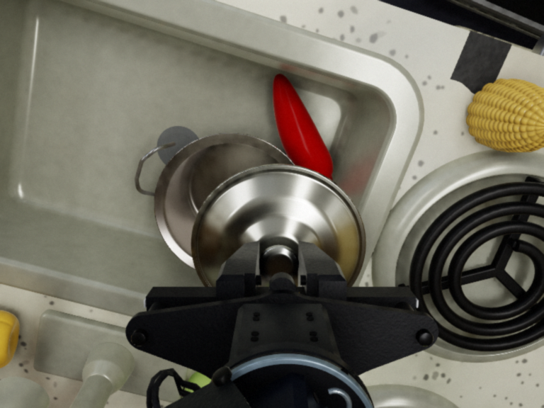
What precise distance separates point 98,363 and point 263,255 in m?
0.136

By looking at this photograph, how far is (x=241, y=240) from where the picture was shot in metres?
0.208

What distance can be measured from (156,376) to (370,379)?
0.704 feet

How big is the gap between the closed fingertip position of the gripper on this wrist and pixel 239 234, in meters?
0.024

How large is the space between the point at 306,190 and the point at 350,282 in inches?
2.25

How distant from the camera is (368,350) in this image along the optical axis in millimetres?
143

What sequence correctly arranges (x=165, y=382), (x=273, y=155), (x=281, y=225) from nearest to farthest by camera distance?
(x=281, y=225)
(x=273, y=155)
(x=165, y=382)

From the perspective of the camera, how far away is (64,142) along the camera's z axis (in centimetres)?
30.4

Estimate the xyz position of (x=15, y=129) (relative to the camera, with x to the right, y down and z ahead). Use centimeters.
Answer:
(-17.7, -5.1, 29.6)

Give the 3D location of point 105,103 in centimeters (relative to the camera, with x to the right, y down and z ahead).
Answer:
(-11.4, -6.9, 29.5)

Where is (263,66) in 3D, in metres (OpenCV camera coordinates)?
(-0.005, -0.091, 0.282)

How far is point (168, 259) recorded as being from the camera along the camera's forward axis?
305mm

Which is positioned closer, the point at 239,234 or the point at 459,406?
the point at 239,234

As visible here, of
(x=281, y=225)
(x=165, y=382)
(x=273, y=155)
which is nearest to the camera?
(x=281, y=225)

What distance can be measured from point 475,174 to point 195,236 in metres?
0.152

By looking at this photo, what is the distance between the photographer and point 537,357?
283 millimetres

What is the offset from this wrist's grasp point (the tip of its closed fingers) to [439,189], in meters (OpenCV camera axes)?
(0.088, -0.038, 0.026)

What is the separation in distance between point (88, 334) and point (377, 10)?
252 mm

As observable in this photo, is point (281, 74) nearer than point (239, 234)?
No

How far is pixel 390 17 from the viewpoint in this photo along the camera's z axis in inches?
8.47

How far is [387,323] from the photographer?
14.1 cm

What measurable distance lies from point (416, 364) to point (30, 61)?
0.326m

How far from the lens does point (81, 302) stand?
0.869 feet

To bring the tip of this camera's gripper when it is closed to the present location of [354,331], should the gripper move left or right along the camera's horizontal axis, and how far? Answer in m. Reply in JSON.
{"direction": "right", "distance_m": 0.024}

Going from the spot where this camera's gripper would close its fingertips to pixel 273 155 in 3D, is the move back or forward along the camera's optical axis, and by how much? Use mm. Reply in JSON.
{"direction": "forward", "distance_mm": 51}

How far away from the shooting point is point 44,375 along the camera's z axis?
11.43 inches

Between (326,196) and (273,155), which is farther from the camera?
(273,155)
